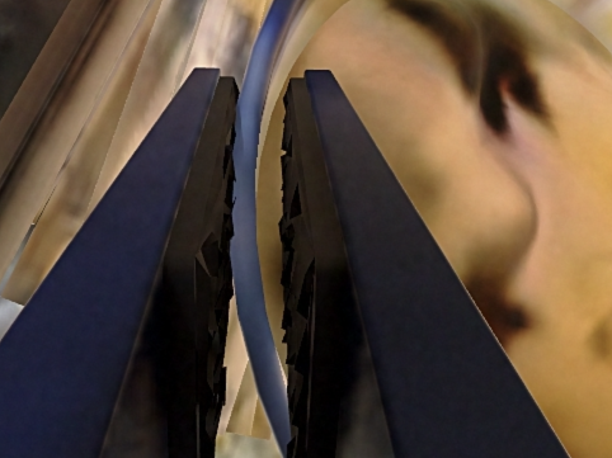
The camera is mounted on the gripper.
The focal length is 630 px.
Checking: how far is the spot at (75, 70) from my camera right now (millimeters)? Answer in JSON. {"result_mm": 209}
The spot at (495, 331): how much farther than the spot at (227, 147) (millimeters)? Answer in JSON. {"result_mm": 48}
The spot at (531, 367) — depth (millimeters)? Answer in JSON. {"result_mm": 114}
Distance of the spot at (70, 103) relative to the spot at (75, 70) (millimeters)? Answer in JSON. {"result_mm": 12}
